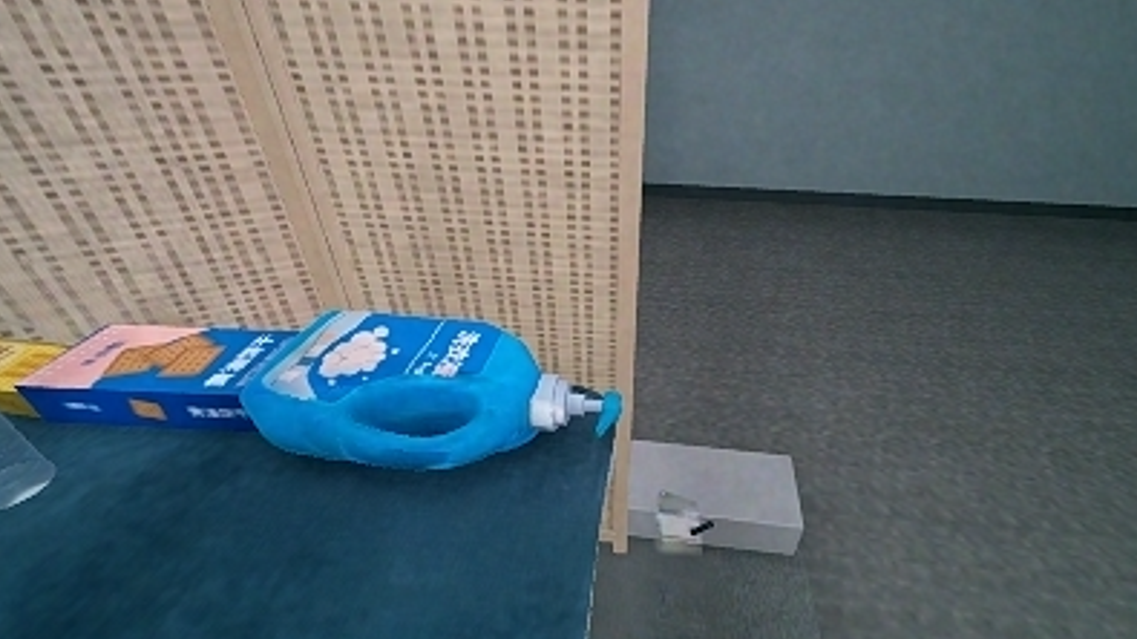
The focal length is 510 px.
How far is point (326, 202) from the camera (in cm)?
73.5
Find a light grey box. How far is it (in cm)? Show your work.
Position in the image: (721, 496)
Endpoints: (710, 543), (720, 449)
Size in pixels = sqrt((720 - 710)**2 + (543 - 449)**2) = 95 px
Physical size ~ 24.0 cm
Distance = focal length * physical size / size in pixels = 510 * 24.0 / 95 = 128.8 cm
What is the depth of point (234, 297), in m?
0.762
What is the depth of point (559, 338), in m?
0.848
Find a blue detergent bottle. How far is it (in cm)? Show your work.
Position in the image: (450, 418)
Endpoints: (251, 379), (529, 402)
Size in pixels = sqrt((529 - 251)**2 + (402 - 379)**2) = 279 px
Physical size ~ 20.5 cm
Distance = focal length * physical size / size in pixels = 510 * 20.5 / 279 = 37.5 cm
